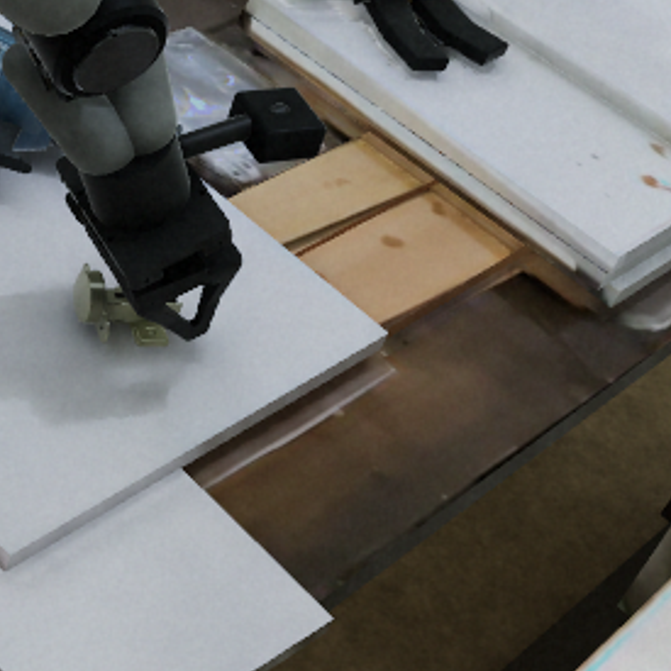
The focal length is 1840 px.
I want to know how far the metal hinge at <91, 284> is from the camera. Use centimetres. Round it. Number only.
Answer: 109
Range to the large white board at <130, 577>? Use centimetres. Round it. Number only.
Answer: 100
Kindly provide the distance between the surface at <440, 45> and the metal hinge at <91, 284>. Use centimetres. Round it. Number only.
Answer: 44
